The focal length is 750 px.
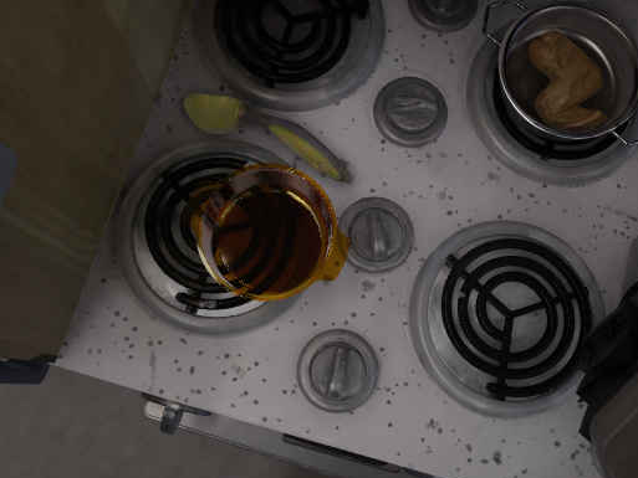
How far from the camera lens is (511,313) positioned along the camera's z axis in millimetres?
499

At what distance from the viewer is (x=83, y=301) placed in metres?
0.51

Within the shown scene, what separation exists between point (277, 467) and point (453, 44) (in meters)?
0.72

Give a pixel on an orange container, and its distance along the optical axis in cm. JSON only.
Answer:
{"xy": [246, 221], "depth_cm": 50.1}

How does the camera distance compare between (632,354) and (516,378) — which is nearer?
(632,354)

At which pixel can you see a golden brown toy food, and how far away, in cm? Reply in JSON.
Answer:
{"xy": [565, 67], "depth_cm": 50.6}

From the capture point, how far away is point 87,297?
1.682 ft

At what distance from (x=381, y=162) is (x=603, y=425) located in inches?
11.11

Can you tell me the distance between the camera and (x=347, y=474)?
2.031 ft

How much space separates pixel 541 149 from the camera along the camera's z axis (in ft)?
1.69

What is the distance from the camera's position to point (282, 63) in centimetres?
52.6

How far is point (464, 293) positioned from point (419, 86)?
152 mm

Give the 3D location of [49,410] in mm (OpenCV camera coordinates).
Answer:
(-374, 237, 1089)

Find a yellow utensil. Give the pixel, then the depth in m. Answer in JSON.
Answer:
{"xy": [208, 114], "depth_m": 0.535}

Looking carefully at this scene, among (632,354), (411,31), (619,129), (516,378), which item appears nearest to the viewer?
(632,354)

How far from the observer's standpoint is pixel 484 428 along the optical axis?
49.7 centimetres

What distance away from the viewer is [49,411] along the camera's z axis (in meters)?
1.09

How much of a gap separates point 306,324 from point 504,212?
0.16 meters

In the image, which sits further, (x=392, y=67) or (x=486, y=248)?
(x=392, y=67)

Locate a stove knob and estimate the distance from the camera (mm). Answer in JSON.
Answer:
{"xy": [381, 229], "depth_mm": 500}

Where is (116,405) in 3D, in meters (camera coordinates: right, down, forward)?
(-0.283, 0.232, 1.091)
